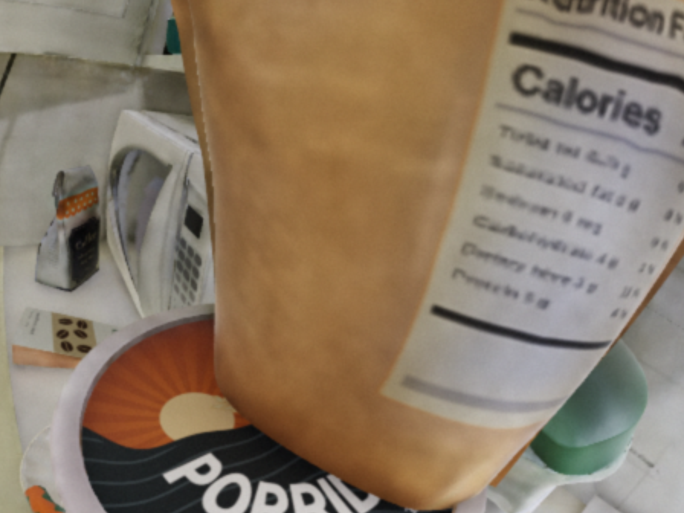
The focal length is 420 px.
Is the coffee bag at (69,231) less than 70 cm out from the lens?
a. No
b. Yes
Answer: b.
From where the camera is, is the spot at pixel (164,90) the more distant one compared to the spot at pixel (611,501)?
a. No
b. Yes
Answer: b.
depth from camera for the spot at pixel (266,438)
a. 4.5 cm
b. 10.8 cm
c. 7.0 cm
d. 16.8 cm
Answer: b.
